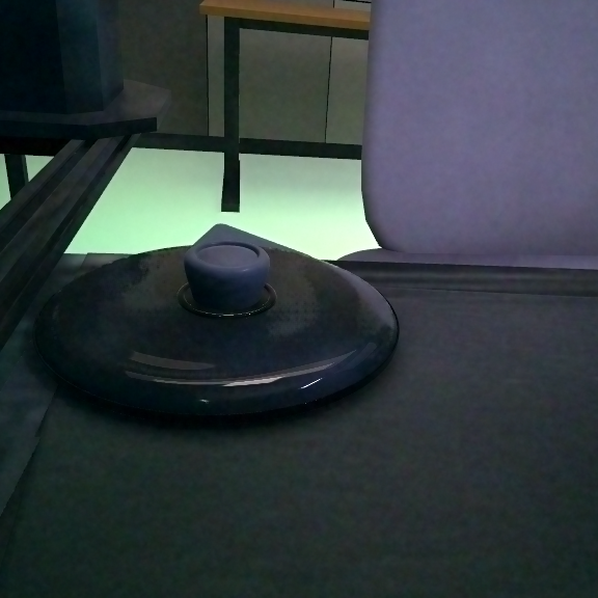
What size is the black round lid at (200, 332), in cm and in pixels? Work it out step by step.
True size: about 11.1 cm
Endpoints: (32, 332), (399, 332)
Size in pixels = 399 - 32 = 367 px
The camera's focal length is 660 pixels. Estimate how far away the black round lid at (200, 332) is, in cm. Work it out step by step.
Depth = focal length * true size / size in pixels = 660 * 11.1 / 367 = 20.0 cm
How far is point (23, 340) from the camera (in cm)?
20.8
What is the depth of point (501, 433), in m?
0.19
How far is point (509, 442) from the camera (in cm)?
18.5
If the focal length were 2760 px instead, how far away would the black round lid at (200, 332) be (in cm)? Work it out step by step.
Depth = focal length * true size / size in pixels = 2760 * 11.1 / 367 = 83.5 cm
